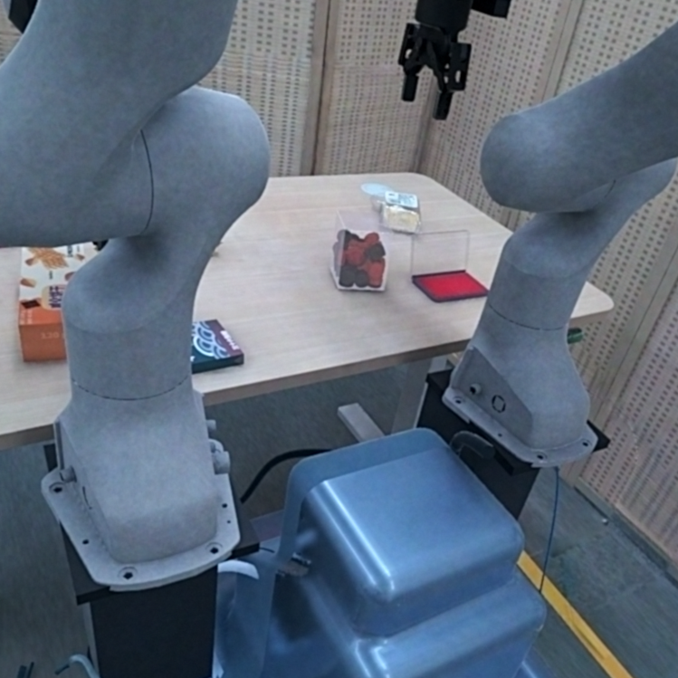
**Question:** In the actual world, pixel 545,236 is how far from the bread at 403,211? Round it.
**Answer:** 60 cm

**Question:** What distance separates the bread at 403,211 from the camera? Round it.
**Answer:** 136 cm

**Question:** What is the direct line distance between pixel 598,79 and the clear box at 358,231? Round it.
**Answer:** 48 cm

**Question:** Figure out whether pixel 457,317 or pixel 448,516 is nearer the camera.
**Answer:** pixel 448,516

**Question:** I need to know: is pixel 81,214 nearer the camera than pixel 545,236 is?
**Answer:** yes

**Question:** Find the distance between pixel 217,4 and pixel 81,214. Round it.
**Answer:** 17 cm

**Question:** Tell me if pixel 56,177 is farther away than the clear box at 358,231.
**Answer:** no

